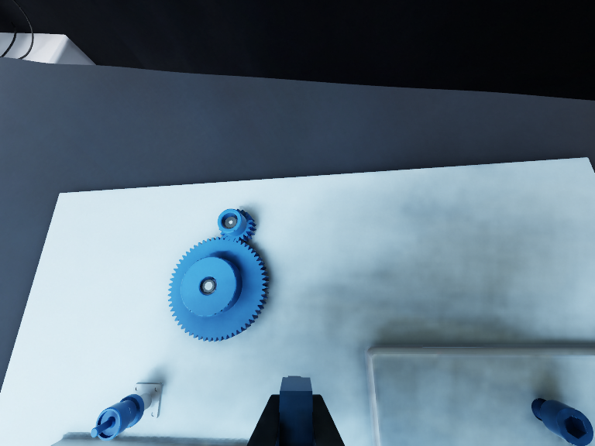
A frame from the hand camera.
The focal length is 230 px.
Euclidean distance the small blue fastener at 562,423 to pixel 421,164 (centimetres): 14.6
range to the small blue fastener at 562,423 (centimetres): 9.4
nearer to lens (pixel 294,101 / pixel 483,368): pixel 483,368
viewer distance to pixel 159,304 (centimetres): 15.4
